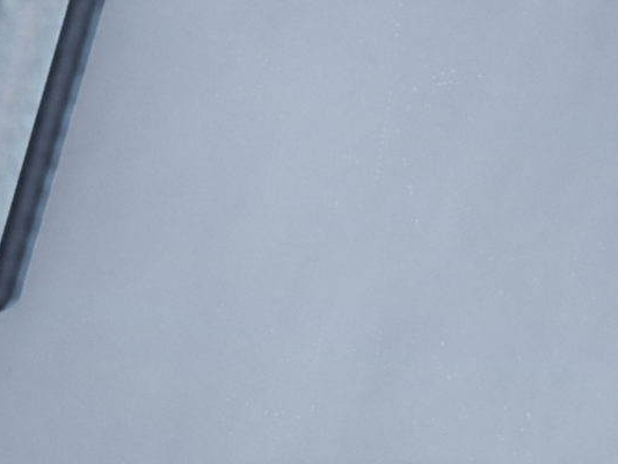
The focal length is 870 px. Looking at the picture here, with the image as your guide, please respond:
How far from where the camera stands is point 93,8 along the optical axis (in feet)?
2.51

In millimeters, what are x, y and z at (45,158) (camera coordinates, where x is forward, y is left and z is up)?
(765, 231, 65)

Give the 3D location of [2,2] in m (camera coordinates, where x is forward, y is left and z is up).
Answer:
(0.663, 0.233, 0.174)

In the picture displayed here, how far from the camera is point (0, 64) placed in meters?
0.67

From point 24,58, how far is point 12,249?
6.94 inches

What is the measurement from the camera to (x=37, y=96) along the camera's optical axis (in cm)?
71.1

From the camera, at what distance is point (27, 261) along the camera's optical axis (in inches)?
31.15

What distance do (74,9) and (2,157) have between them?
0.498 feet

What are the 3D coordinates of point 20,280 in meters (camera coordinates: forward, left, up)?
(0.787, 0.261, -0.044)

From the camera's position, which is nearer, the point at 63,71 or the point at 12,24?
the point at 12,24

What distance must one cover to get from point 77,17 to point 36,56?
0.08 meters

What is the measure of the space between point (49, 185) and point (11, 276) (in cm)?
8.9

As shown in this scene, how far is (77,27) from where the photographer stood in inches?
29.72

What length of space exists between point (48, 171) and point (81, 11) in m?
0.14

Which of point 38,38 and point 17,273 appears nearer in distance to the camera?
point 38,38

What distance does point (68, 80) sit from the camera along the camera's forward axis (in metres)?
0.76

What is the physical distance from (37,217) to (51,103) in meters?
0.10

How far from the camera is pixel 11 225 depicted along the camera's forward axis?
75.7cm

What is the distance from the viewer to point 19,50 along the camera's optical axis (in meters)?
0.68

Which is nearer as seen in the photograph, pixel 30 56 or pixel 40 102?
pixel 30 56

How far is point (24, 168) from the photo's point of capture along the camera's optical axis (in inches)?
29.68
